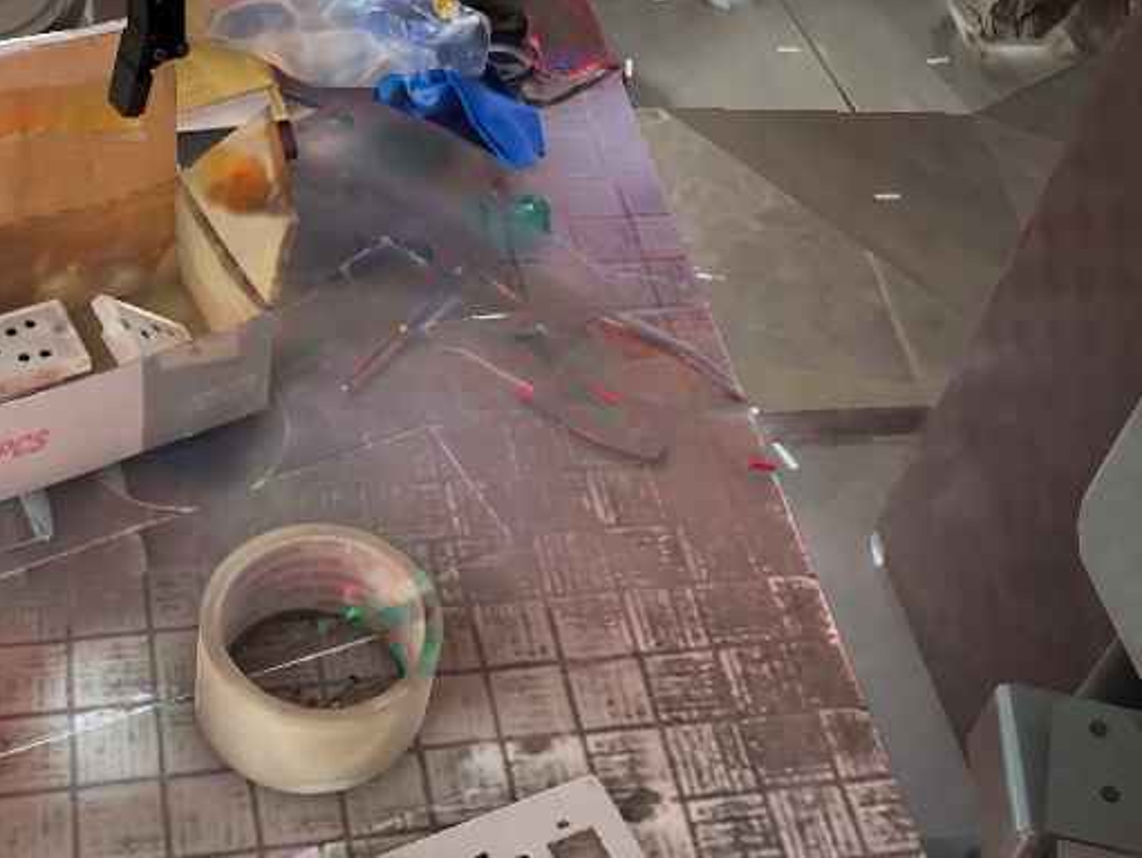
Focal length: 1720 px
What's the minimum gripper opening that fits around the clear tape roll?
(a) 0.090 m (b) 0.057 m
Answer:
a
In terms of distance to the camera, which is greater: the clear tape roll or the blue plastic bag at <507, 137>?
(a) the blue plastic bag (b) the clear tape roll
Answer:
a
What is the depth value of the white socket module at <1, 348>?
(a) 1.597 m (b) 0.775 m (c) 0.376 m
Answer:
b
